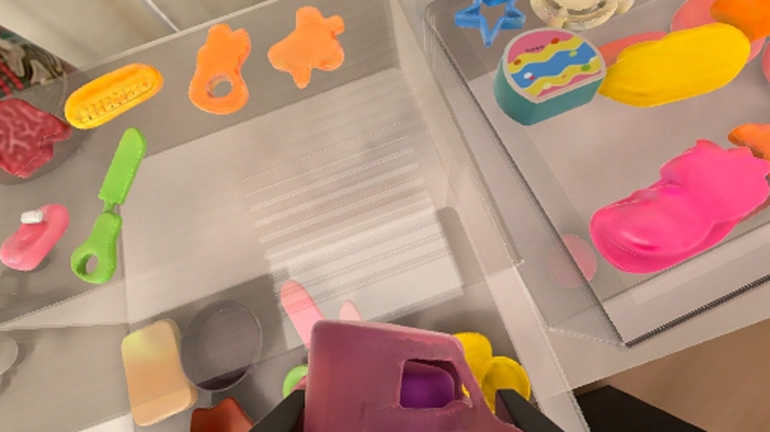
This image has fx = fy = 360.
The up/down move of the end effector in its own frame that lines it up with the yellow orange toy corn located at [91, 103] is 8.7 cm up.
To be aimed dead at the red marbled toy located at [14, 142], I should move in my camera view up.
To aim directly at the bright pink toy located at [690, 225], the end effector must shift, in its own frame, up.
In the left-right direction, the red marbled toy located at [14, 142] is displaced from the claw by 25.4 cm to the left.
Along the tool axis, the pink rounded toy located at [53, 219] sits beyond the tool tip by 13.6 cm.
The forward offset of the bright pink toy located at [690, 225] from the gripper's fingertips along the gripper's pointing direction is 8.7 cm.
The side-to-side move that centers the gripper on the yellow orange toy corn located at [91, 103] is 21.0 cm to the left.
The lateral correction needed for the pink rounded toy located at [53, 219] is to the left.
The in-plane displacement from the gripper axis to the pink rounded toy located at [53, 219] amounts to 20.8 cm to the left and 1.4 cm up.
